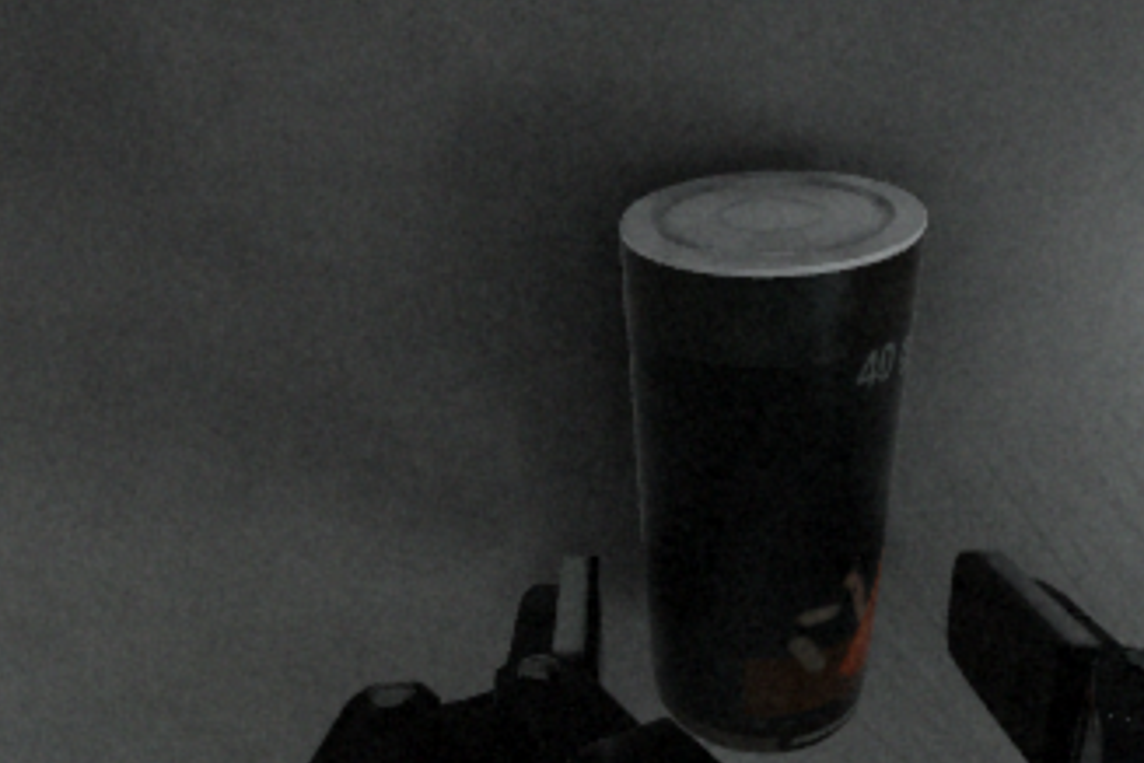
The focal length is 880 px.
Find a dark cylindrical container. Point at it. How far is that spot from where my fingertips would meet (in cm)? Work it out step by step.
Where the fingertips would meet: pixel (770, 586), depth ≈ 16.7 cm
Dark cylindrical container: pixel (750, 642), depth ≈ 13.8 cm
Ahead = object depth - fingertip depth = 13.8 - 16.7 = -2.9 cm
Right of the fingertips ≈ -0.8 cm
Down from the fingertips ≈ 0.5 cm
Distance = √(ahead² + right² + down²) = √((-2.9)² + (-0.8)² + 0.5²) = 3.0 cm
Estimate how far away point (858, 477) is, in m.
0.123
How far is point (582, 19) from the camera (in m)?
0.125
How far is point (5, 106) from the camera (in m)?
0.132
